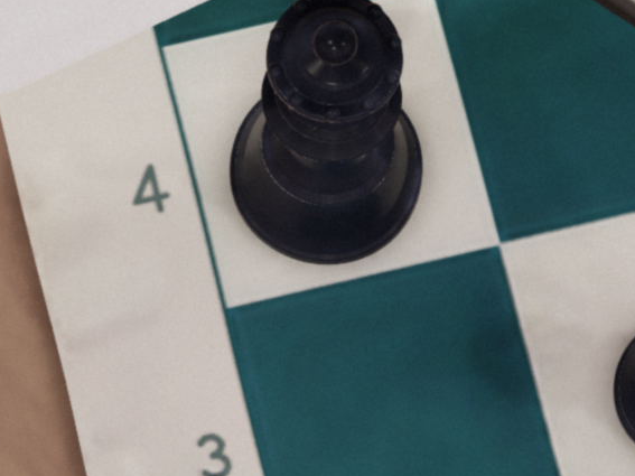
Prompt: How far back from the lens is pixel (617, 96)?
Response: 0.554 metres

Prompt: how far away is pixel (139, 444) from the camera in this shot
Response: 0.540 metres

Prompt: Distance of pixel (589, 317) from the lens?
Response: 0.546 metres

